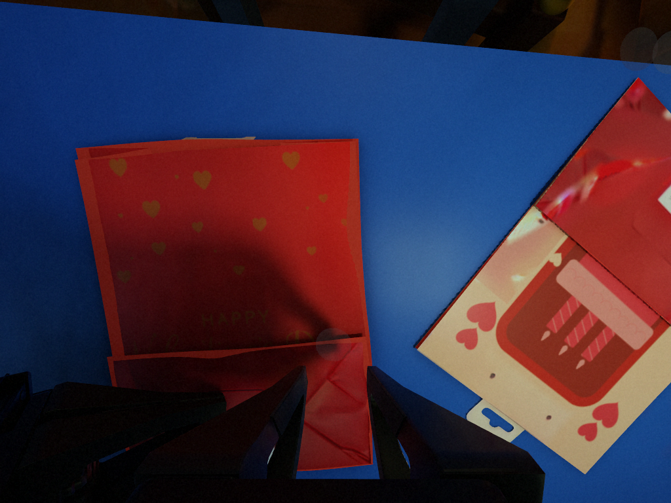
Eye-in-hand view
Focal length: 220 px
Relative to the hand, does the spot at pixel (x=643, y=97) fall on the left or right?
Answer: I'd say right.
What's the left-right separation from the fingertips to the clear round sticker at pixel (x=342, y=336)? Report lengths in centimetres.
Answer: Estimate: 0.4 centimetres right.
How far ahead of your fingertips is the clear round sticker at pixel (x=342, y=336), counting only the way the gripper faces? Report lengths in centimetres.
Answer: 2.6 centimetres in the pointing direction.
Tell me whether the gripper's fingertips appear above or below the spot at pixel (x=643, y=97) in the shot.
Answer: The gripper's fingertips appear below the spot at pixel (x=643, y=97) in the shot.
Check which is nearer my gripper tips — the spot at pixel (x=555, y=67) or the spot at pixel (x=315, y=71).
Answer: It's the spot at pixel (x=315, y=71).
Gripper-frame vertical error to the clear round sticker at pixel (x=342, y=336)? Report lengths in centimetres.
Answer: Nudge it 1.0 centimetres up.
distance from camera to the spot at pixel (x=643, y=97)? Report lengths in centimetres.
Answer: 14.6 centimetres or so.
